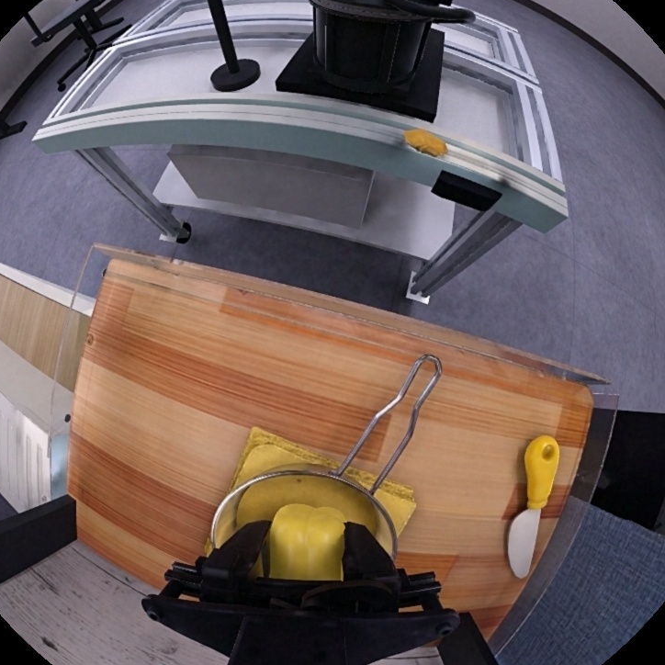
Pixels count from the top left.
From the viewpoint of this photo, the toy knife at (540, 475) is 6 in away.
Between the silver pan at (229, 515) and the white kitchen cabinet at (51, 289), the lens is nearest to the silver pan.
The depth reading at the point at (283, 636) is 2 in.
